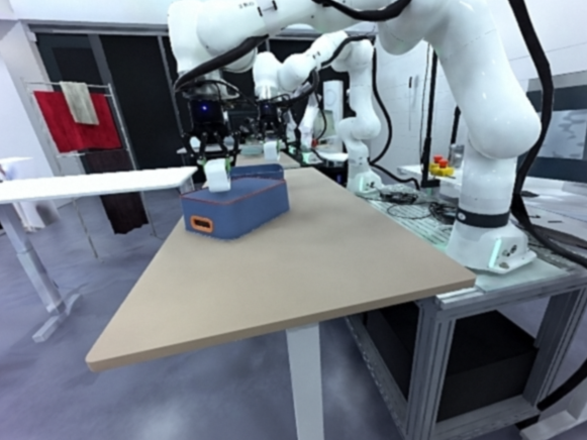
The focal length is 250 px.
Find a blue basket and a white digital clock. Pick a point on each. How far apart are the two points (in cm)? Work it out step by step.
Blue basket: at (235, 206), depth ≈ 59.5 cm
White digital clock: at (215, 180), depth ≈ 60.1 cm
Offset across the image ≈ 8.2 cm
Depth offset = 60.1 - 59.5 = 0.6 cm
Distance = sqrt(offset across the image^2 + depth offset^2) = sqrt(8.2^2 + 0.6^2) = 8.2 cm
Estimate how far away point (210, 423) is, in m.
1.041
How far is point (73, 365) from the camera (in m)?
1.320
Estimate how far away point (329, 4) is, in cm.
46.7
